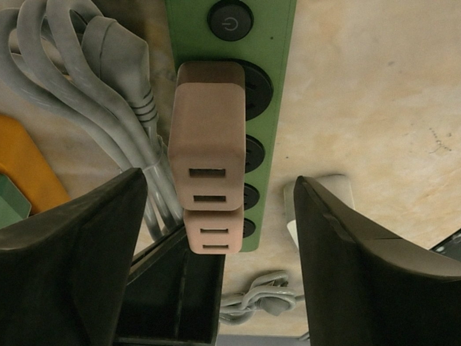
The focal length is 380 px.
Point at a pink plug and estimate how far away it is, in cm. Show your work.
Location: (204, 184)
Edge pixels: (205, 210), (208, 61)
Apparent size = sqrt((208 - 205)^2 + (210 - 61)^2) = 149 px
Real size: about 5.8 cm
Depth = focal length * real size / apparent size = 380 * 5.8 / 149 = 14.8 cm
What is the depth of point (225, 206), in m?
0.152
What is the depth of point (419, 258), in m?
0.073
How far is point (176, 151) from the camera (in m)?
0.124
